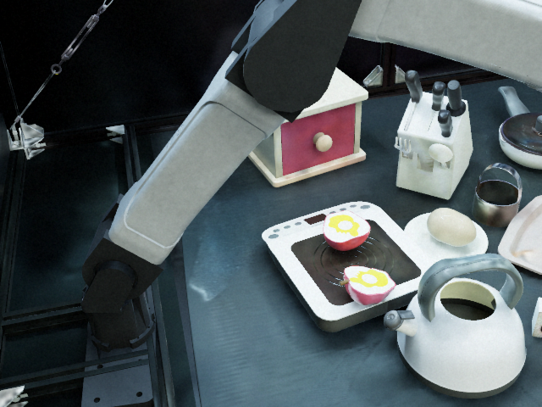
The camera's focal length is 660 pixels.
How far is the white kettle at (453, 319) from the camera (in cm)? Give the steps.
Physical size: about 13.6 cm
Endpoints: (451, 257), (457, 397)
Size in pixels = sqrt((457 - 451)^2 + (397 - 257)^2) = 140 px
Depth = focal length * physical size / size in pixels = 660 * 13.6 / 140 = 64.1 cm
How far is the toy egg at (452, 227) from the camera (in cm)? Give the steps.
Physical size: about 6.0 cm
Endpoints: (427, 217), (475, 237)
Size in pixels = sqrt((475 - 427)^2 + (237 - 217)^2) = 52 px
Depth = focal length * physical size / size in pixels = 660 * 6.0 / 52 = 76.2 cm
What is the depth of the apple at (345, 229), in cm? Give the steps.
Physical size: about 5.4 cm
Endpoints: (323, 235), (369, 224)
Size in pixels = sqrt((369 - 323)^2 + (235 - 224)^2) = 47 px
Depth = focal length * physical size / size in pixels = 660 * 5.4 / 47 = 75.8 cm
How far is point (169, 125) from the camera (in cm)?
106.1
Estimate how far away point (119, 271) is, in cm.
59.8
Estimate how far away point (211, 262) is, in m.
0.81
